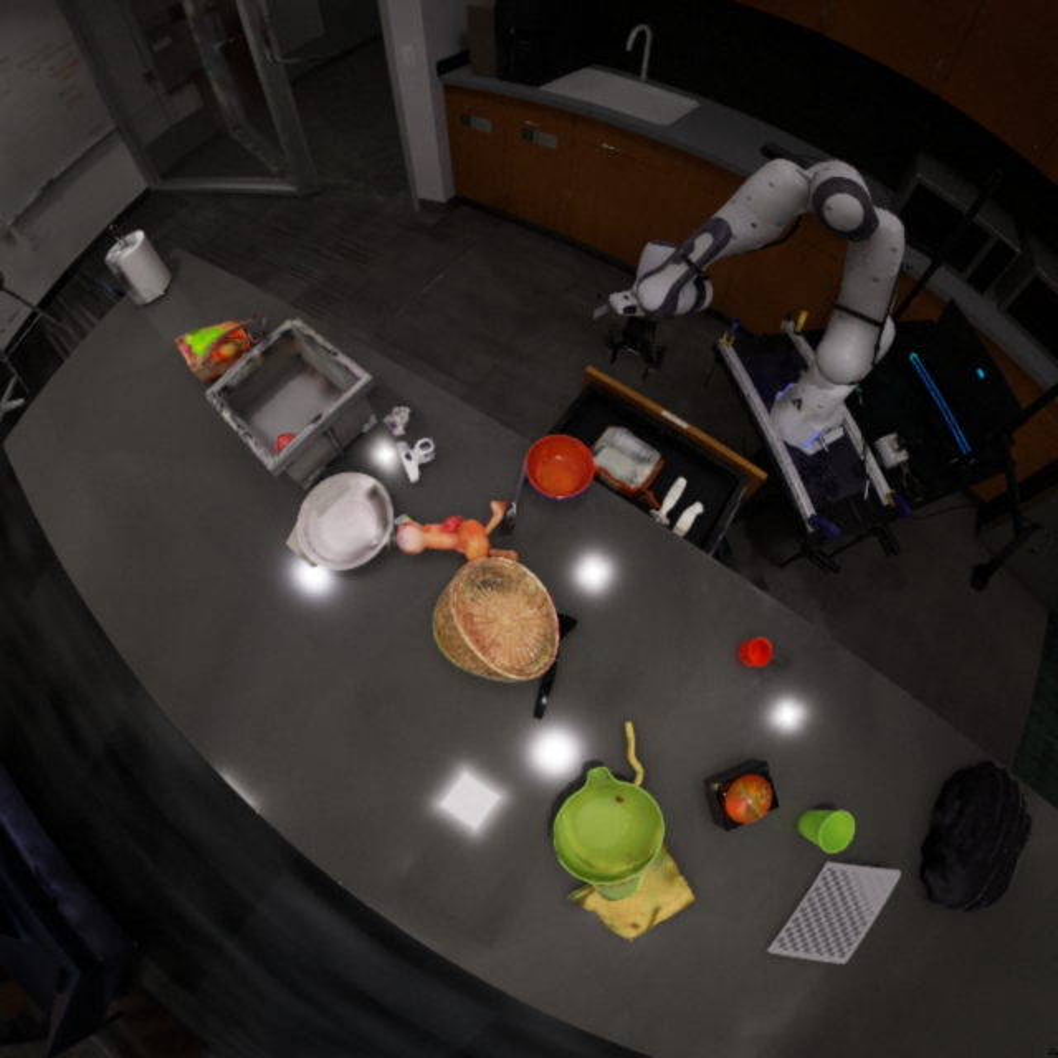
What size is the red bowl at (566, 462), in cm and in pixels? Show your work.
True size ≈ 14.0 cm
Edges: (525, 466), (594, 466)
Size in pixels = 594 - 525 = 69 px
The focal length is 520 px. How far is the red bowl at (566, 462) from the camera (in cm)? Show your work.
Depth = focal length · true size / size in pixels = 520 · 14.0 / 69 = 105.5 cm
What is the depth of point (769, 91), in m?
1.579
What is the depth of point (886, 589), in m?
1.917
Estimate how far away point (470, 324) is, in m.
2.357
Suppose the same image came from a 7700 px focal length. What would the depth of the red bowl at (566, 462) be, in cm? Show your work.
Depth = focal length · true size / size in pixels = 7700 · 14.0 / 69 = 1562.3 cm
